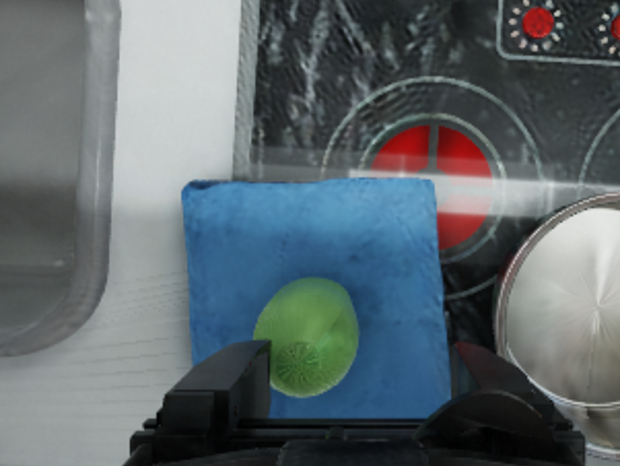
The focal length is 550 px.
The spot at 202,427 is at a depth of 12.4 cm.
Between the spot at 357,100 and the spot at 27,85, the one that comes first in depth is the spot at 357,100.
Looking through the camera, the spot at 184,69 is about 22.7 cm away.
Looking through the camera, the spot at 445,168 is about 21.8 cm away.
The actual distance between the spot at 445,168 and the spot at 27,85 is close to 21.6 cm.
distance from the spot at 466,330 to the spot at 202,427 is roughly 13.3 cm
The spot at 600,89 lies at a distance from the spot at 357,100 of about 9.9 cm.
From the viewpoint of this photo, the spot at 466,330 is 22.4 cm away.
